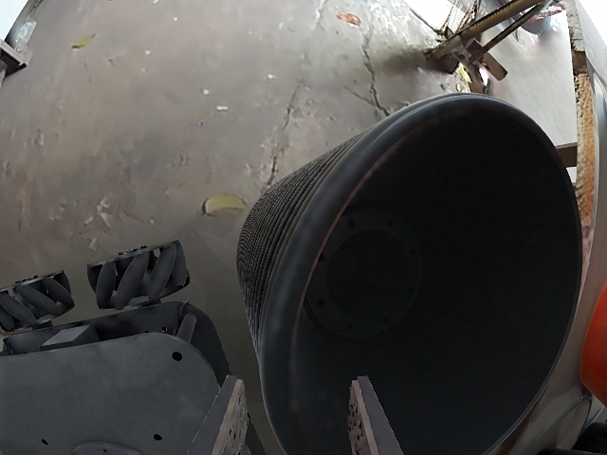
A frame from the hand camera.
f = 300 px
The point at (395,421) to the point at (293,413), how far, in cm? 16.3 centimetres
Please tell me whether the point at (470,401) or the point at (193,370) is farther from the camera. The point at (193,370)
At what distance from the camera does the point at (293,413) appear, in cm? 12.5 centimetres
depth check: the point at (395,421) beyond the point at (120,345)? No
